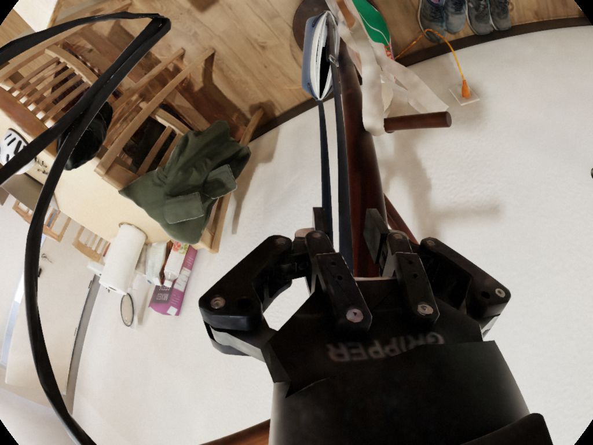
<question>Find the distance between point (335, 285) and the camera. Report lengths in millimeters.</question>
<answer>roughly 85 millimetres</answer>
<question>Find the distance between the dark green jacket at (193, 189) and the camera. Report lengths in millimeters.</question>
<answer>roughly 639 millimetres</answer>
<question>Find the distance between the paper towel roll at (125, 262) and the camera. Report lengths in millimeters.</question>
<answer>roughly 848 millimetres</answer>
<question>Find the distance between the blue bag at (313, 55) and the camera. Report lengths in millimeters.</question>
<answer>roughly 447 millimetres</answer>
<question>Find the distance between the tote bag at (361, 49) and the camera. Report lengths in millimeters.</question>
<answer>roughly 320 millimetres</answer>
<question>Find the distance between the chair at (70, 62) and the camera. Report lengths in millimeters.</question>
<answer>roughly 460 millimetres</answer>
<question>What's the distance from my viewpoint to point (208, 309) in millimeters?</question>
<answer>roughly 78 millimetres</answer>
